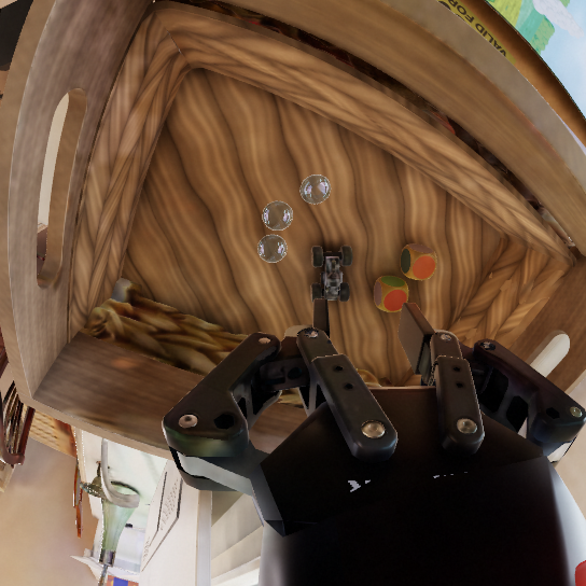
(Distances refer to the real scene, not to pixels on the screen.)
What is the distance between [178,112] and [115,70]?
0.07 m

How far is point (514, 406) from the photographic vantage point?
97mm

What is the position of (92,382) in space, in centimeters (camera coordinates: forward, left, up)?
(12.8, 9.9, -4.2)

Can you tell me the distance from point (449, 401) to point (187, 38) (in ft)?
0.56

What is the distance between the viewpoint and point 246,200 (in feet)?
0.60

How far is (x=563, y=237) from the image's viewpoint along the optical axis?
0.468 ft

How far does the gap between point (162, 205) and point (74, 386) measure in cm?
11.5

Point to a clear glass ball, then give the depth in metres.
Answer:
(274, 247), 0.188 metres

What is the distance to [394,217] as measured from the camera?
0.632ft

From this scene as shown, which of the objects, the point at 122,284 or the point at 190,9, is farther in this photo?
the point at 122,284

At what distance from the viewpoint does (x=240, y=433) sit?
74mm

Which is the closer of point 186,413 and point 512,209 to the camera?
point 186,413

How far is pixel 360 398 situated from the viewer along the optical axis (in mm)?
80

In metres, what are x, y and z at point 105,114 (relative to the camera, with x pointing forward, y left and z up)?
(0.092, 0.071, 0.068)

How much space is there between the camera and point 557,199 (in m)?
0.09

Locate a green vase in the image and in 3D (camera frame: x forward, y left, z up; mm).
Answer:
[111, 515], at (640, 534, -631)

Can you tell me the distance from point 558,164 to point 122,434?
19.3 centimetres

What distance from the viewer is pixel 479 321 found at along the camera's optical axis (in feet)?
0.67

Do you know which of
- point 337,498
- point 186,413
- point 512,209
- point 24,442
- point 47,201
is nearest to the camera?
point 337,498

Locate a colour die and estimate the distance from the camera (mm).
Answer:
(392, 291), 197 mm
